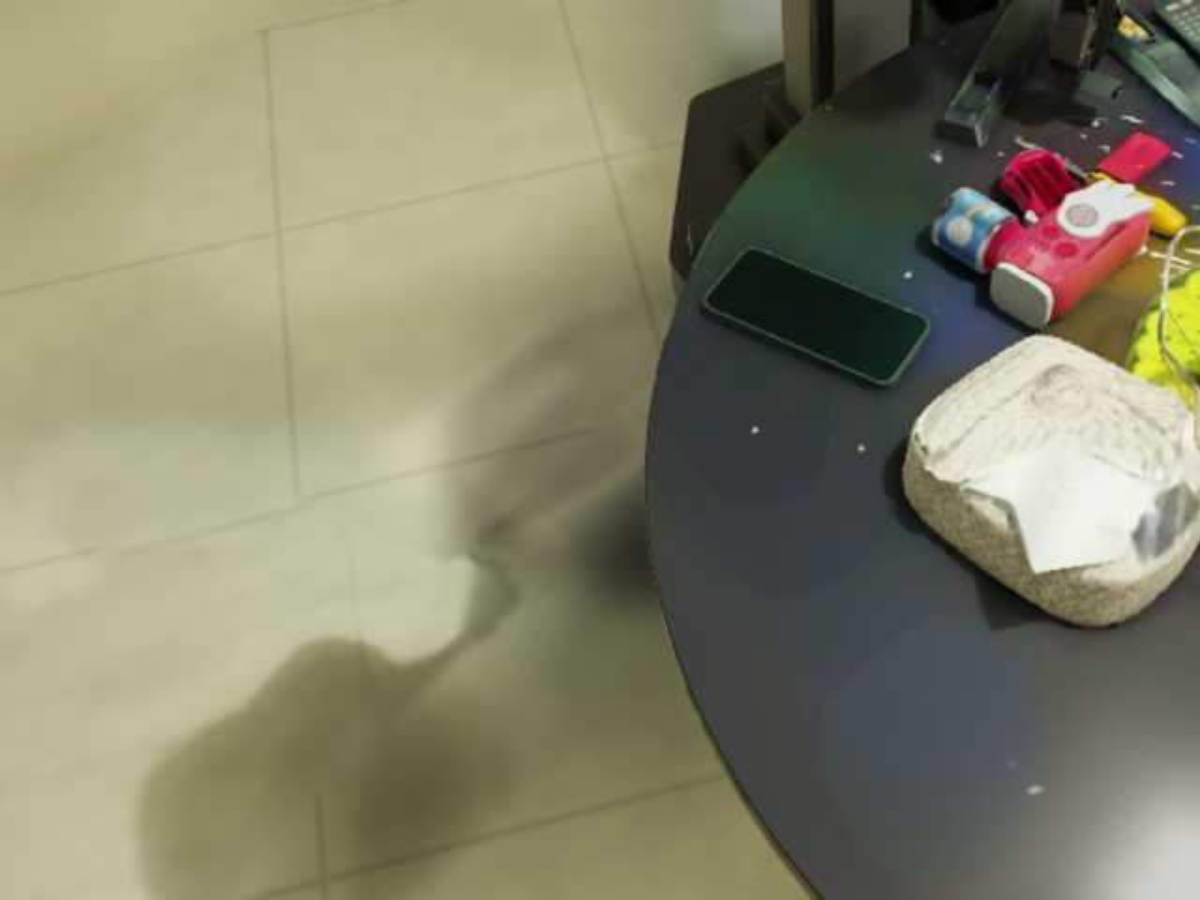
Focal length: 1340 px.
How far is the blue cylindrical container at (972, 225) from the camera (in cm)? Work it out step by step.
True size ≈ 5.3 cm
Edges: (954, 254), (989, 199)
Size in pixels = √((989 - 954)² + (254 - 199)²) = 65 px
Depth = focal length · true size / size in pixels = 1340 · 5.3 / 65 = 109.3 cm
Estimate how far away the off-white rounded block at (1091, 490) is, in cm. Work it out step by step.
True size ≈ 20.5 cm
Edges: (950, 388), (1188, 561)
Size in pixels = √((1188 - 950)² + (561 - 388)²) = 294 px
Depth = focal length · true size / size in pixels = 1340 · 20.5 / 294 = 93.4 cm
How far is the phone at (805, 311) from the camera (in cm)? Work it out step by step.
True size ≈ 17.7 cm
Edges: (724, 275), (913, 359)
Size in pixels = √((913 - 724)² + (359 - 275)²) = 207 px
Depth = focal length · true size / size in pixels = 1340 · 17.7 / 207 = 114.6 cm
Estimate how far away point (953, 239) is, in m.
1.087
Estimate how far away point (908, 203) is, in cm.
116.3
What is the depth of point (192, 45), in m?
2.546
